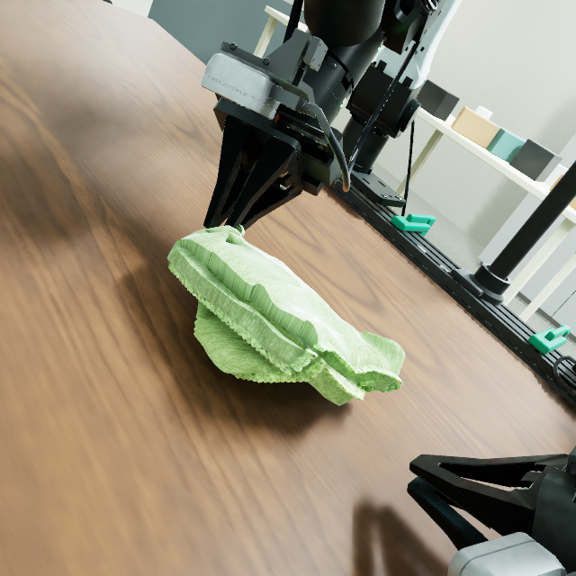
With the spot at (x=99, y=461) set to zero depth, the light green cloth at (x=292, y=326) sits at 5.6 cm.
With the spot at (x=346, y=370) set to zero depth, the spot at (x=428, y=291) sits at 30.4 cm.
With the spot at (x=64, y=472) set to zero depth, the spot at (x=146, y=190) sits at 25.5 cm.
